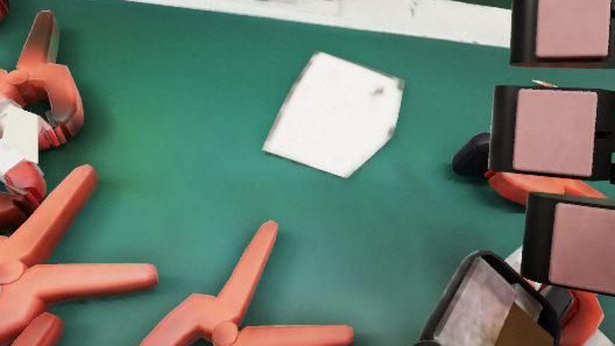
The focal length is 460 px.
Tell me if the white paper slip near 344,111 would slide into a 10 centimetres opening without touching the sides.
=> yes
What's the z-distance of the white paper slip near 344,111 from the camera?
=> I'd estimate 27 centimetres.
